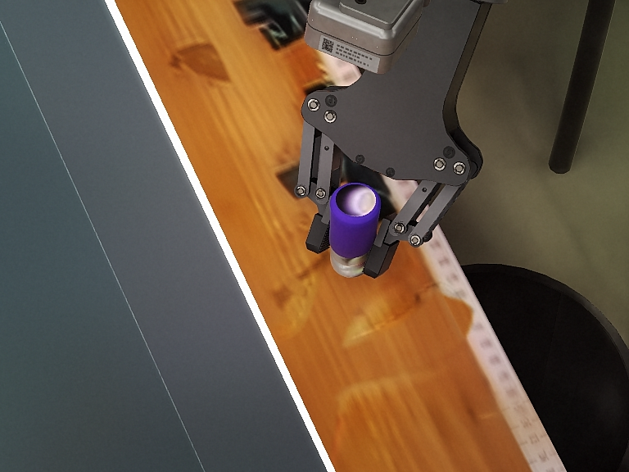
[request] Compute the depth of point (403, 106) in camera coordinates. Tell me briefly.
[reply] 1.22 metres.
[request] What's the depth to point (328, 173)? Tell me briefly.
[reply] Roughly 1.24 metres.
[request] What's the depth of point (323, 227) in this frame? Tell me briefly.
[reply] Around 1.25 metres.
[request] How much is the distance from point (433, 79) to point (328, 173)? Tell me briefly.
[reply] Approximately 0.07 metres.
[request] From where this photo was taken, how far away is point (384, 31)? Answer in a sentence.
[reply] I'd say 1.09 metres.
[request] Need depth of point (441, 35) from the camera. Answer in a sentence.
[reply] The camera is 1.21 metres from point (441, 35).
